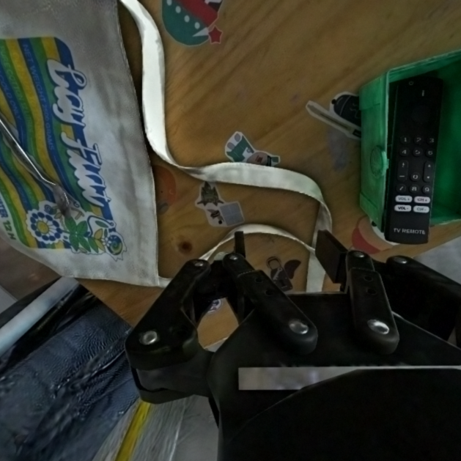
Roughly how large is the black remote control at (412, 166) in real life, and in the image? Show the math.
Actual size ≈ 15.4 cm
Edge pixels: (405, 243), (421, 76)
Size in pixels = √((421 − 405)² + (243 − 76)²) = 168 px
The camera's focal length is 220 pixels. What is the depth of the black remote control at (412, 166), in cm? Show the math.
Distance = focal length × actual size ÷ size in pixels = 220 × 15.4 ÷ 168 = 20.2 cm
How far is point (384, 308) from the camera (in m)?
0.079
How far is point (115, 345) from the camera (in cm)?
53.1
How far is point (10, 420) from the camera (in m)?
0.326
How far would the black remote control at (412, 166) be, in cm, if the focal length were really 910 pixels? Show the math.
Distance = focal length × actual size ÷ size in pixels = 910 × 15.4 ÷ 168 = 83.4 cm
